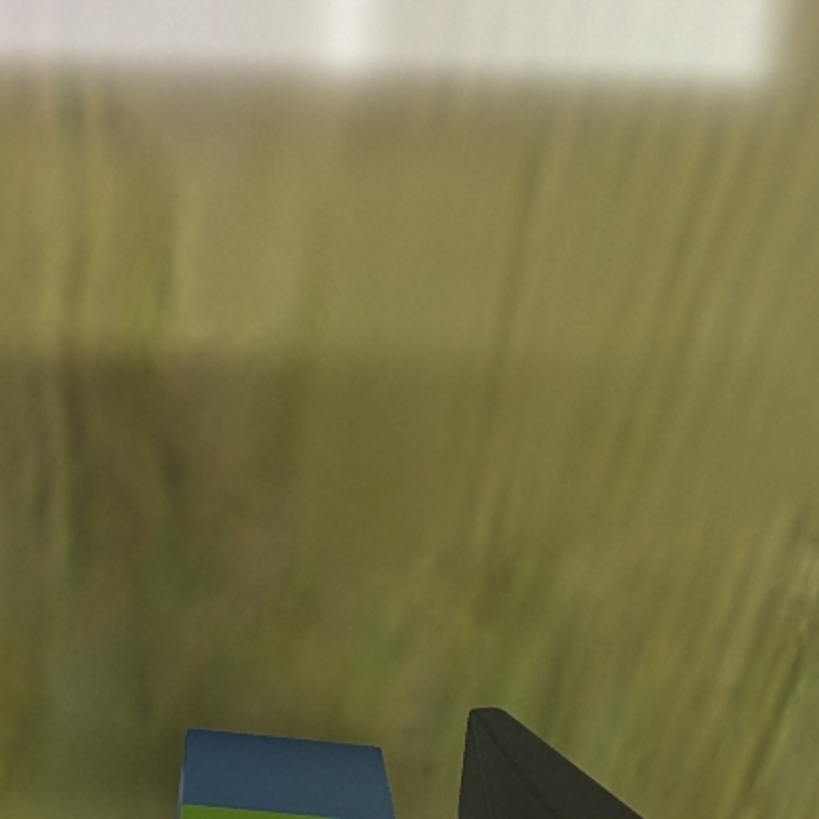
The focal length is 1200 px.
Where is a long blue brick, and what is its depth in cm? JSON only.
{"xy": [247, 758], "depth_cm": 18.7}
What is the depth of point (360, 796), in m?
0.181
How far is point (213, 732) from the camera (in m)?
0.192
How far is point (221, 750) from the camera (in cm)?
18.8
